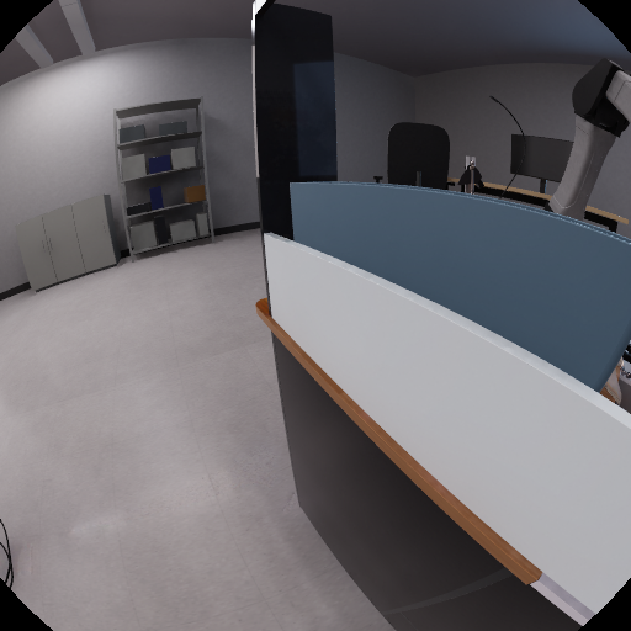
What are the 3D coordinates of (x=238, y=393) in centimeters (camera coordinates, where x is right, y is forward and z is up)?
(-27.4, 95.4, -27.8)

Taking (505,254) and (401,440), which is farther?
(401,440)

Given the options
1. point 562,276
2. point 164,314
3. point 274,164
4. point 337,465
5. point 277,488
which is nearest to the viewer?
point 562,276

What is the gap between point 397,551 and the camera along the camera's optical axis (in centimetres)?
20.5

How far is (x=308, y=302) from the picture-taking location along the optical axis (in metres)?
0.23

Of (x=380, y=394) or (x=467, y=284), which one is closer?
(x=467, y=284)

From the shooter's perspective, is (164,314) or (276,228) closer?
(276,228)

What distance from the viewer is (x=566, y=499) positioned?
0.216 ft

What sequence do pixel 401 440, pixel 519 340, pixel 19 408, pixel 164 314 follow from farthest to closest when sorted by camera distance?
pixel 164 314 → pixel 19 408 → pixel 401 440 → pixel 519 340

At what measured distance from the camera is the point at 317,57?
22.0cm

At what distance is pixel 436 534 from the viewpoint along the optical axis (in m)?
0.15

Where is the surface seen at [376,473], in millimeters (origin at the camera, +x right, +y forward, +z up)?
(50, 205, -131)

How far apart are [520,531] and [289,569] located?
1.912 feet

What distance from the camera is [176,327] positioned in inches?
54.64

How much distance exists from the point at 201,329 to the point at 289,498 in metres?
0.99

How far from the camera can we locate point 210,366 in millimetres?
1093

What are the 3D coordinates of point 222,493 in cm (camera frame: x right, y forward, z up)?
(-24.2, 60.7, -46.3)

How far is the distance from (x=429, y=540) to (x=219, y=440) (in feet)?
2.45

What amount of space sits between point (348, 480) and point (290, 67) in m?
0.44

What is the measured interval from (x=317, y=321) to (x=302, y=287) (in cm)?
3.1

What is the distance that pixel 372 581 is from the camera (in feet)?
0.98

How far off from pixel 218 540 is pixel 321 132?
0.80 m

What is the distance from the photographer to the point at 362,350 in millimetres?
180
